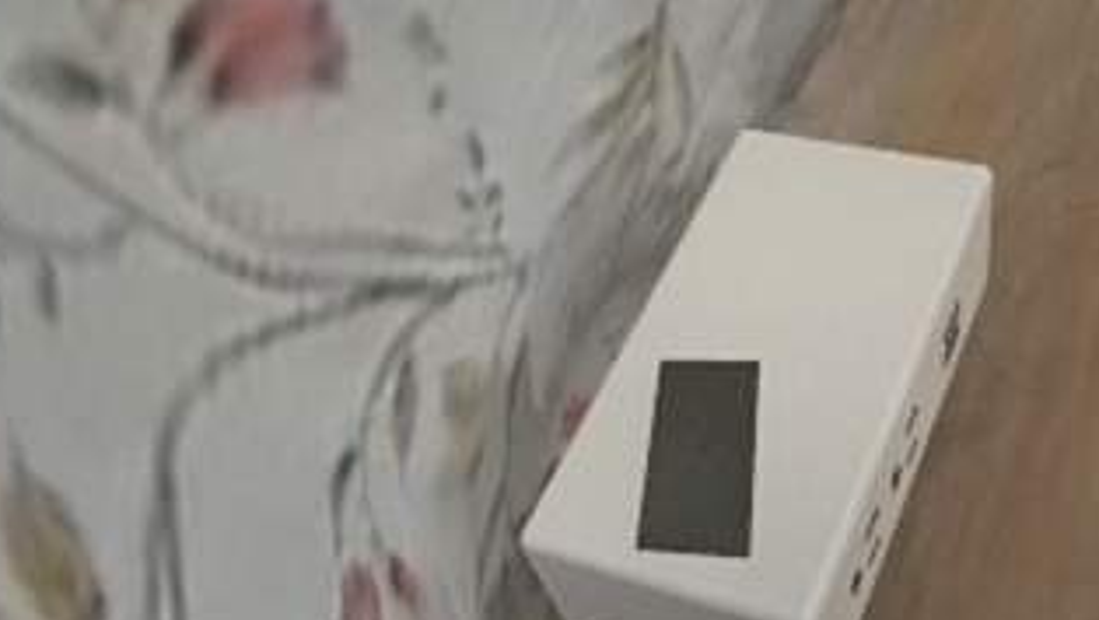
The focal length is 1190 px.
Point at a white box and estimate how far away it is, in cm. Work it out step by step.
Position in the image: (729, 362)
Endpoints: (627, 339), (923, 450)
Size in pixels = sqrt((923 - 627)^2 + (450 - 339)^2) = 316 px
Actual size: about 7.9 cm
Distance from the camera = focal length * actual size / size in pixels = 1190 * 7.9 / 316 = 29.8 cm
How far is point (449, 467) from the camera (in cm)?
28.9
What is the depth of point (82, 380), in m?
0.166
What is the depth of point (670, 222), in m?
0.381
